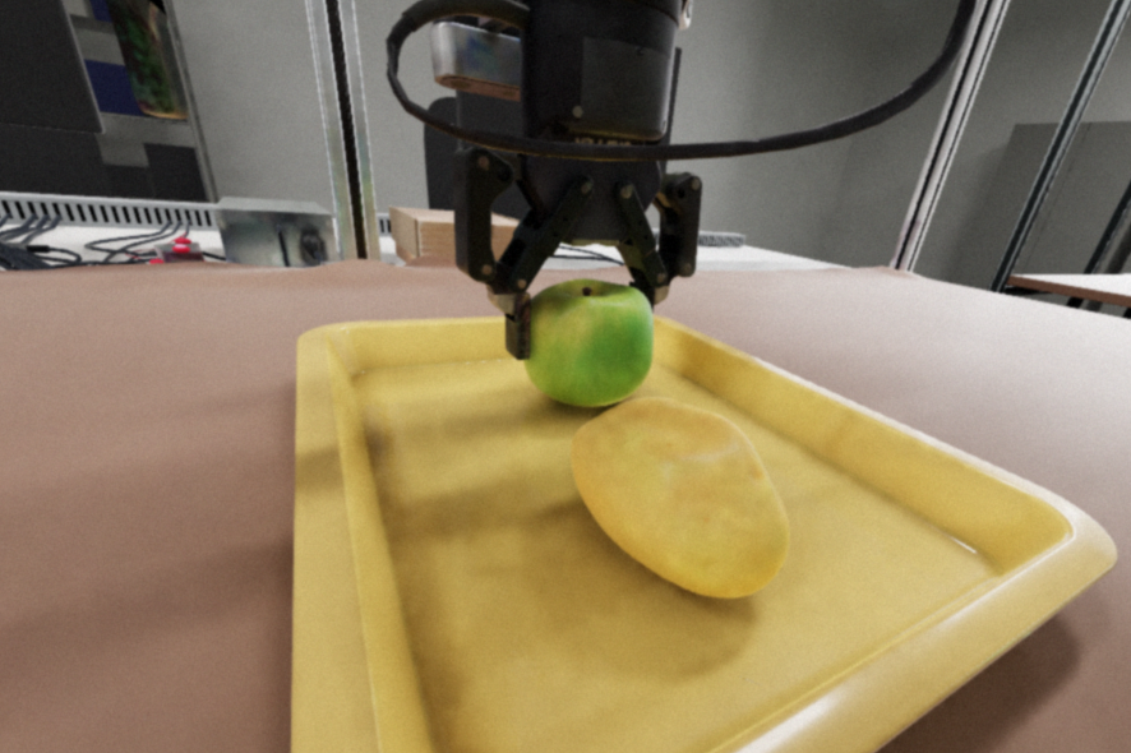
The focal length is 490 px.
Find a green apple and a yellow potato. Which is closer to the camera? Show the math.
Green apple: at (569, 346), depth ≈ 26.0 cm
Yellow potato: at (734, 541), depth ≈ 14.0 cm
Compare the depths: 14.0 < 26.0
Closer to the camera: yellow potato
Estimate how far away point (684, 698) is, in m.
0.133
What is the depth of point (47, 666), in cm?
12.9
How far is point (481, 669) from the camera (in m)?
0.135
